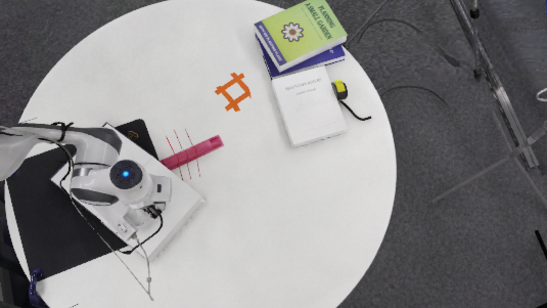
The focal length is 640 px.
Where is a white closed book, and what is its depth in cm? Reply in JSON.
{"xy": [299, 108], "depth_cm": 202.9}
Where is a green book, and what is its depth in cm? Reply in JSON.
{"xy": [303, 27], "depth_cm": 210.4}
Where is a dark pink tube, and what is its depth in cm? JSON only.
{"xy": [194, 152], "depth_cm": 195.8}
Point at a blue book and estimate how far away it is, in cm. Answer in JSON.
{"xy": [329, 54], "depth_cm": 212.3}
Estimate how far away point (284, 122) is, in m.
2.037
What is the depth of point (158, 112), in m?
2.031
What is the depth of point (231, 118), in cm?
204.1
